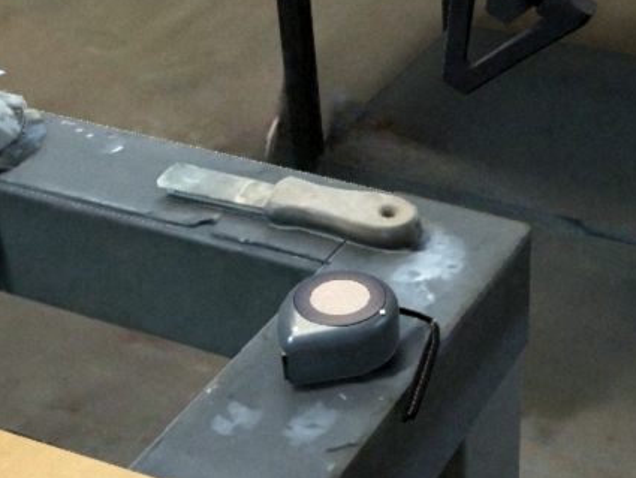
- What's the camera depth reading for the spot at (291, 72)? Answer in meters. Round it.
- 2.60 m
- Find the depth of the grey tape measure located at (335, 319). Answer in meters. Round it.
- 0.68 m
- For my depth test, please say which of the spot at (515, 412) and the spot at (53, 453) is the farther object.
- the spot at (515, 412)
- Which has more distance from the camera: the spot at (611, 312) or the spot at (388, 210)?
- the spot at (611, 312)
